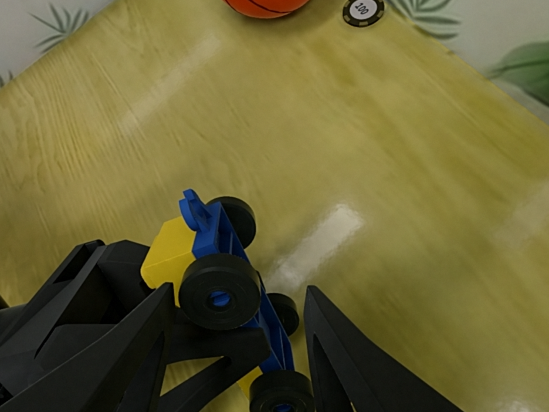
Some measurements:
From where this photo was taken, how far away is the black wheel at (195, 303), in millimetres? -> 103
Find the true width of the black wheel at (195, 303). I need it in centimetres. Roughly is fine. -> 3
